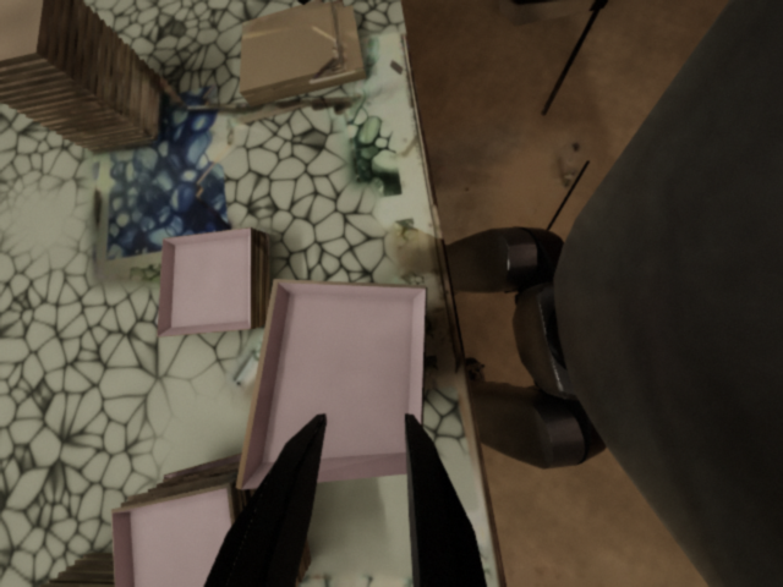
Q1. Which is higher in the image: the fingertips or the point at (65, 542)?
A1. The fingertips

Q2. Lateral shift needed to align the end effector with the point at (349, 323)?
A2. 16 mm to the left

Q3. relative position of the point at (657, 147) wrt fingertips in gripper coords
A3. 81 mm to the right; 99 mm up; 6 mm forward

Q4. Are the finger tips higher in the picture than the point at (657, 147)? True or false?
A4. False

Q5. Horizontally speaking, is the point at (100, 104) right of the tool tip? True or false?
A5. False

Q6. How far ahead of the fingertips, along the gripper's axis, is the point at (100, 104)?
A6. 284 mm

